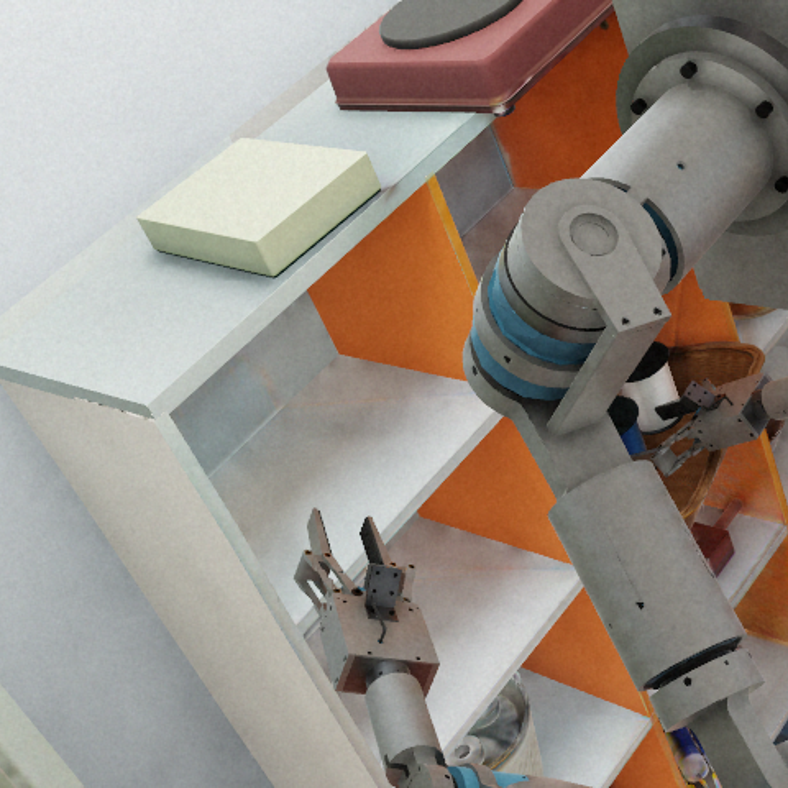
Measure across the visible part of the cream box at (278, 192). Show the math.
Physical size ≈ 18.9 cm
Endpoints: (190, 259), (336, 149)
Size in the image = √((336 − 190)² + (259 − 149)²) = 183 px
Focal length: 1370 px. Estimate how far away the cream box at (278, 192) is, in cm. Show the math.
Distance from the camera = focal length × physical size / size in the image = 1370 × 18.9 / 183 = 141.5 cm
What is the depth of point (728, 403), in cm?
165.7
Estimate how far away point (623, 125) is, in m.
0.998
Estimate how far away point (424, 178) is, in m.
1.436
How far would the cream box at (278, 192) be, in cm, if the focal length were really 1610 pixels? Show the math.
Distance from the camera = focal length × physical size / size in the image = 1610 × 18.9 / 183 = 166.3 cm
